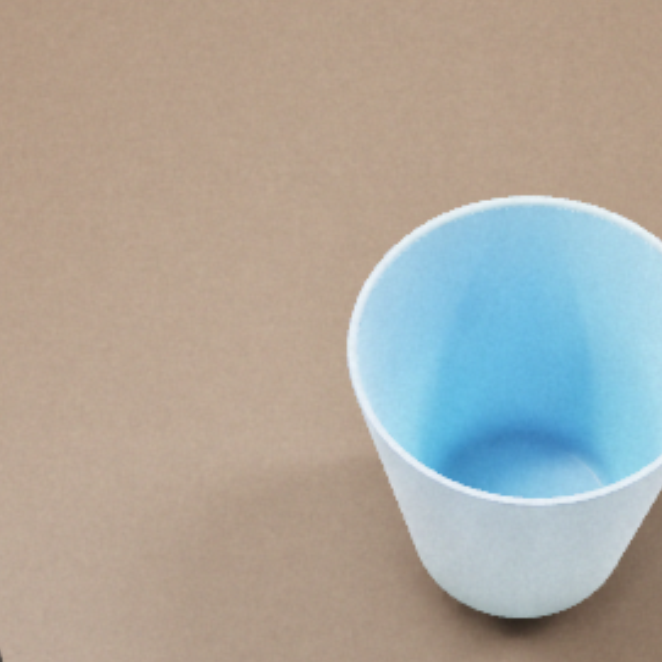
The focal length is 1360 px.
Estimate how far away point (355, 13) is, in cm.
43.7
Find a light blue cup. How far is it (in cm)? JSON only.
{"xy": [543, 423], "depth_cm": 35.6}
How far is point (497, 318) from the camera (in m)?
0.324
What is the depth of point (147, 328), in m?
0.382
